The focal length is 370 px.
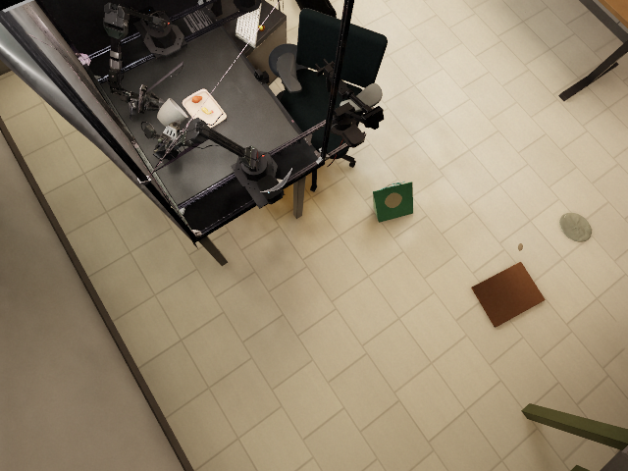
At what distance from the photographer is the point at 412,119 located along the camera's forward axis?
9.545ft

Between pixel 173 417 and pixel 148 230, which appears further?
pixel 148 230

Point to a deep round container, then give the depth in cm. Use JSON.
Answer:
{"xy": [175, 111], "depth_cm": 181.6}

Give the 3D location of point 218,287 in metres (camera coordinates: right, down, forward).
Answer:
(-0.638, 0.344, 2.464)

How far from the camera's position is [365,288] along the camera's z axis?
8.265 ft

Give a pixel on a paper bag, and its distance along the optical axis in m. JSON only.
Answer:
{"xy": [384, 202], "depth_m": 2.465}

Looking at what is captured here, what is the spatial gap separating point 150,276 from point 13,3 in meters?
2.099

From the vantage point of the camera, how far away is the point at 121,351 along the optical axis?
7.302 ft

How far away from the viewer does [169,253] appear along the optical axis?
98.62 inches

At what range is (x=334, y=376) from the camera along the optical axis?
2354 mm

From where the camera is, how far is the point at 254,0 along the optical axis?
2117 millimetres

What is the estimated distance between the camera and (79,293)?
2.196 meters

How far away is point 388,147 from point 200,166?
152.2 centimetres

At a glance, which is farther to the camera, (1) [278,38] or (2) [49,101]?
(1) [278,38]

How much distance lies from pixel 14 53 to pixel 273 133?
4.203 feet

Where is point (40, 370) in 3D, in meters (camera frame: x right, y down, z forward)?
(-1.089, 0.538, 1.472)

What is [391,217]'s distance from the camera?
2.643 metres

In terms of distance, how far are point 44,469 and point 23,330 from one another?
1.917 ft

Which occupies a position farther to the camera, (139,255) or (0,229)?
(139,255)
